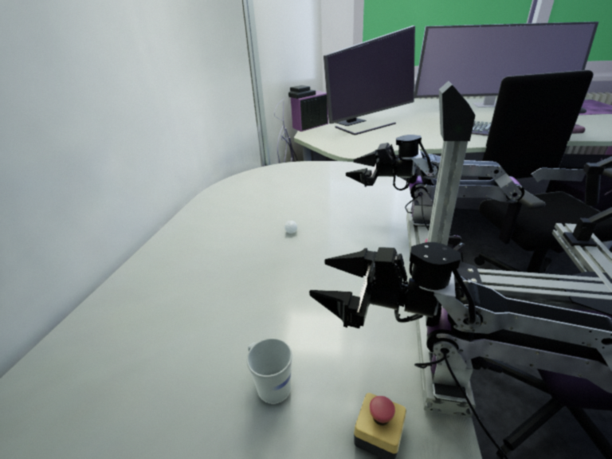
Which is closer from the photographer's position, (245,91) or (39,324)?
(39,324)

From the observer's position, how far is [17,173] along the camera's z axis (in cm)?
74.1

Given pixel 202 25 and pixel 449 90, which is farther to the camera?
pixel 202 25

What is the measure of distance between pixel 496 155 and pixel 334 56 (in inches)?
39.56

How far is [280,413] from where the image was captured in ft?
2.05

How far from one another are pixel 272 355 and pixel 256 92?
1.28 meters

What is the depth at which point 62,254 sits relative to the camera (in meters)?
0.86

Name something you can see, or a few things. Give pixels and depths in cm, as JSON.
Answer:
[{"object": "stop button", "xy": [370, 423], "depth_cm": 54.4}, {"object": "white cup", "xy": [267, 352], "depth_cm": 66.0}]

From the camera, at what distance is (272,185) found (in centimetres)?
148.8

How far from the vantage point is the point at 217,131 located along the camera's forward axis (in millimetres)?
1535

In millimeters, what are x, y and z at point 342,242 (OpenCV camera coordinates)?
(117, 43, 1084)

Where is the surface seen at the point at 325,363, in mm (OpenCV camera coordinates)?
(41, 284, 708)

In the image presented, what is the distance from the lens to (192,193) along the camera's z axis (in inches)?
56.87

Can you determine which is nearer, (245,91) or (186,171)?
(186,171)

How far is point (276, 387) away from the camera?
60.6 centimetres

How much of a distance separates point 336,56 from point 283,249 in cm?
124.1

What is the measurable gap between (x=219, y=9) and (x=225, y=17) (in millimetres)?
33

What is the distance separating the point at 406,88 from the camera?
2.21 m
